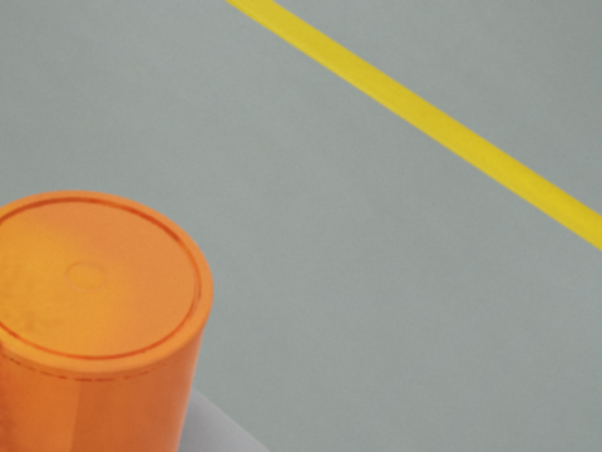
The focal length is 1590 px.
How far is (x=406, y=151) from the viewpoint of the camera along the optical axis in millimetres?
1828

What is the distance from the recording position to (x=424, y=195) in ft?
5.822

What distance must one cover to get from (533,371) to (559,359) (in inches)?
1.46

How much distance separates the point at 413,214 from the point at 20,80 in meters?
0.462

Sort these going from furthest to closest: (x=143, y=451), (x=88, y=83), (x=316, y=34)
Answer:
(x=316, y=34), (x=88, y=83), (x=143, y=451)

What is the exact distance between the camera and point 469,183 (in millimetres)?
1806

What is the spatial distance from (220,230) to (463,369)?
0.294 meters

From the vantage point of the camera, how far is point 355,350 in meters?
1.573

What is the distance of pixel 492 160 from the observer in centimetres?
184.6

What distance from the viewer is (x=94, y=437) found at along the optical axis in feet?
0.927

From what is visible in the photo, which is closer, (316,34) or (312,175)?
(312,175)

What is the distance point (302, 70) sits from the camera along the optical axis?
190.4 cm

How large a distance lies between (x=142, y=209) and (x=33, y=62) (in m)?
1.547

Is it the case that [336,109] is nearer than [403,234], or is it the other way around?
[403,234]

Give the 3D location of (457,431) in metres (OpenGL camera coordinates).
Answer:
(0.149, -0.196, -1.520)

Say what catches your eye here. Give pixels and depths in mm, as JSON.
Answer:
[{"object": "orange cylinder", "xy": [33, 304], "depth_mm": 279}]

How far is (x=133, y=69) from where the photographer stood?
6.037 ft

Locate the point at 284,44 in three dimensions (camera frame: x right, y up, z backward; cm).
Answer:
(-2.1, 22.0, -193.6)
